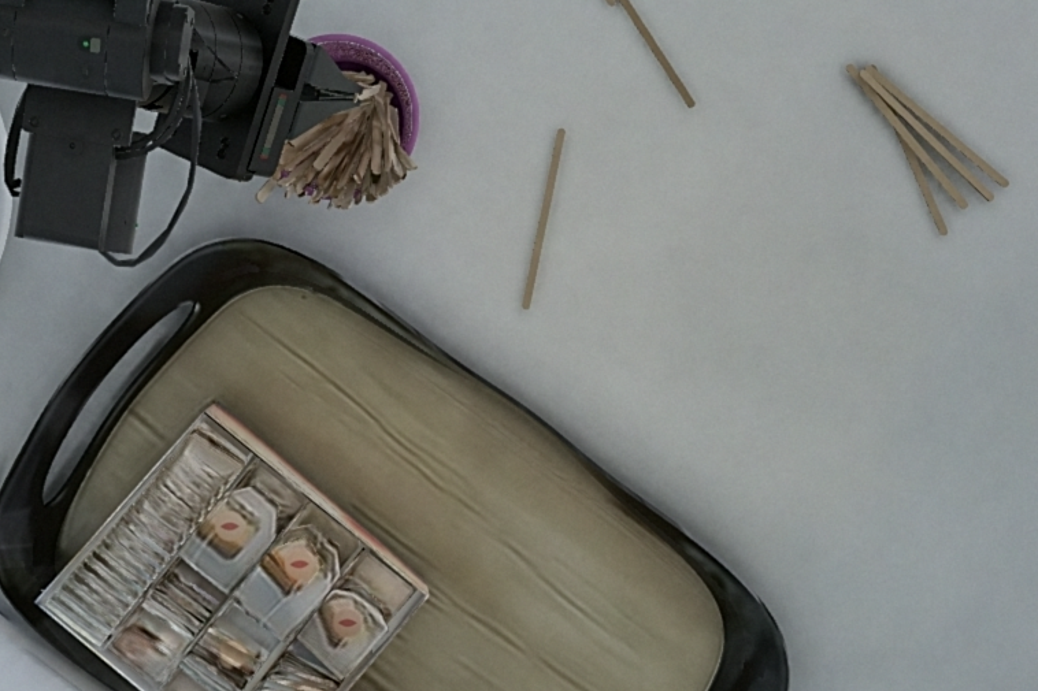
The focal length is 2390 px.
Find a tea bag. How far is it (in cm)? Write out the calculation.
Pixel: (271, 606)
Endpoints: (257, 623), (326, 535)
Size in the image = √((326 − 257)² + (623 − 535)²) = 112 px
True size ≈ 6.4 cm
Distance from the camera = focal length × true size / size in the image = 2390 × 6.4 / 112 = 136.6 cm
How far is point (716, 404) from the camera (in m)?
1.417
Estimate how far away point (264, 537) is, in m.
1.366
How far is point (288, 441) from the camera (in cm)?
142.4
